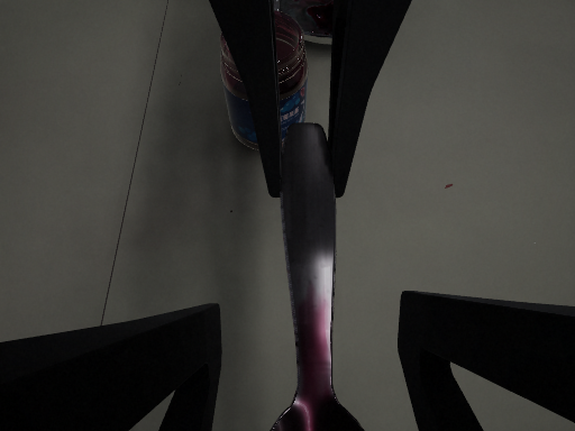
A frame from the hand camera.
Could you work out the distance between the point at (534,268) and the spoon at (313,195)? (in inches) Use a full sentence. A string stretched from the point at (534,268) to the spoon at (313,195) would measure 8.4 inches.
Could you work out the distance between the point at (158,249) and the point at (474,65)? (in inches) Use a full sentence. A string stretched from the point at (158,249) to the point at (474,65) would measure 11.8 inches.
Could you work out the distance between the point at (413,155) and the point at (20,258)? (in inches) Use a full sentence. A string stretched from the point at (413,155) to the point at (20,258) would measure 11.2 inches.
Could you work out the distance between the point at (290,11) and the point at (429,139)? (in inches) Use a full sentence. A string stretched from the point at (290,11) to the point at (429,139) would measure 7.2 inches.
Is it the point at (413,155) or the spoon at (313,195) that's closer to the camera? Use a full sentence. Depth-wise, of the point at (413,155) and the spoon at (313,195), the nearer is the spoon at (313,195).
Which of the point at (474,65) and the point at (20,258) is at the front, depth-wise? Use a full sentence. Weighing the point at (474,65) against the point at (20,258) for camera distance, the nearer is the point at (20,258).
